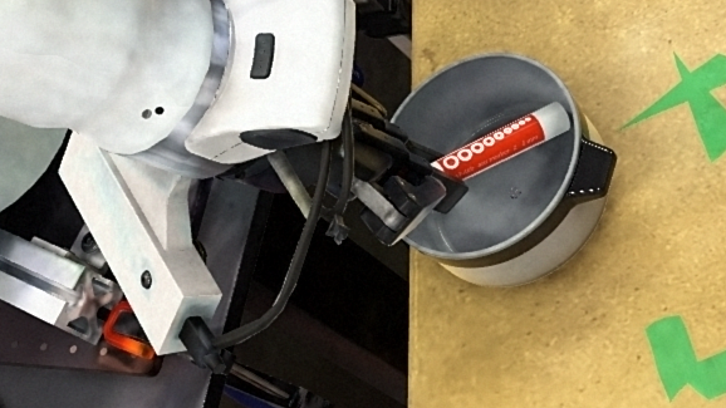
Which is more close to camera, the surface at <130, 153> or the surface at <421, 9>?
the surface at <130, 153>

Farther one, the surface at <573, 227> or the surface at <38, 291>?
the surface at <38, 291>

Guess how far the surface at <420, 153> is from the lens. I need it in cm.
81.3cm

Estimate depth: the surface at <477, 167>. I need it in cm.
82.2cm

